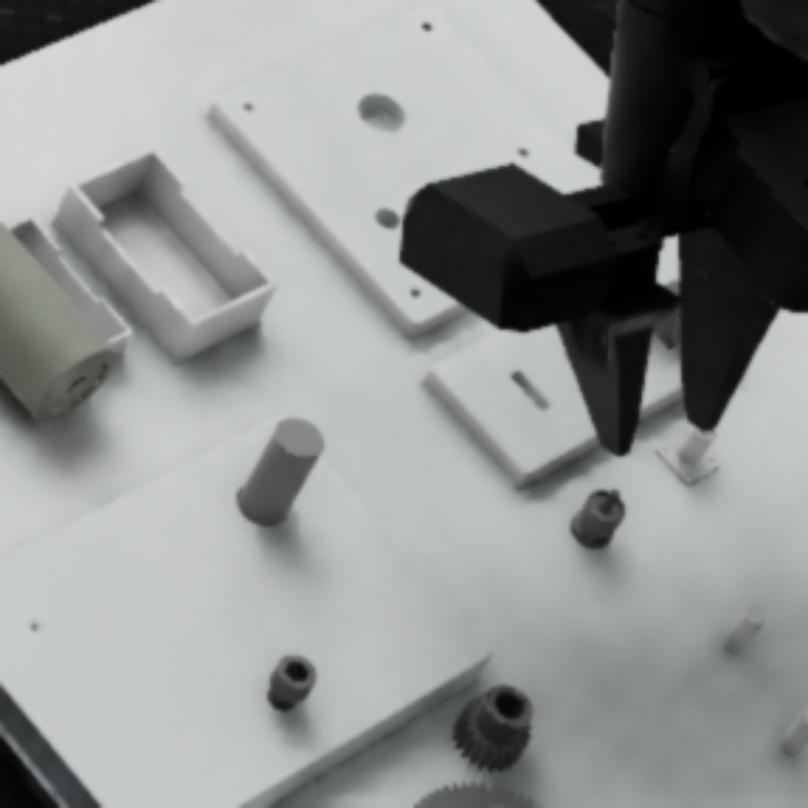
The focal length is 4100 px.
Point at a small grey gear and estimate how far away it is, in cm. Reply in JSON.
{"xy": [508, 727], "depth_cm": 126.0}
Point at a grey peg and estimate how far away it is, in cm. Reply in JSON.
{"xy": [277, 488], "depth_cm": 127.2}
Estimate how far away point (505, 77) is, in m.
1.48
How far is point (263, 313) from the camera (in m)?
1.36
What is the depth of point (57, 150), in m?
1.38
